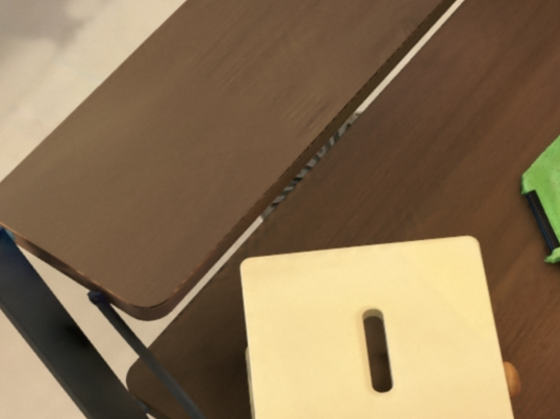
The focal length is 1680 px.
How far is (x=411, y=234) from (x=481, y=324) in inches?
7.32

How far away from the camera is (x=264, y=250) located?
1.18 metres

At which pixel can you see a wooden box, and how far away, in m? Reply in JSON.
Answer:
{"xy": [375, 343], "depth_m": 1.099}

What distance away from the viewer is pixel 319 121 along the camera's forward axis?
1.08 metres

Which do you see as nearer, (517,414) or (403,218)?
(517,414)

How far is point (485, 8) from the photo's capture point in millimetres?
1306

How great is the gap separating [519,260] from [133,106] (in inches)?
11.40

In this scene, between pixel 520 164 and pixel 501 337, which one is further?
pixel 520 164

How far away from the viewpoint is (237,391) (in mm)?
1116

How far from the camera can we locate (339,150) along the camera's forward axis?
123.1 cm

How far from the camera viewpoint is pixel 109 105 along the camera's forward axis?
1.10 meters

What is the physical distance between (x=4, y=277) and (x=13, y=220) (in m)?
0.04

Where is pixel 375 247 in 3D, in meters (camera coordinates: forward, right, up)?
(1.042, 0.059, -0.024)

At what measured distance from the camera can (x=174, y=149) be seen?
1.08m

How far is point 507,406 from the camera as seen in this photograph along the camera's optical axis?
0.97m

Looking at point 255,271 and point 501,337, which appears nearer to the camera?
point 255,271

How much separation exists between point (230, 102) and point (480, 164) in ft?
0.71

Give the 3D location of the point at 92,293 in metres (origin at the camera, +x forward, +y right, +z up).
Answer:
(1.023, -0.115, -0.052)
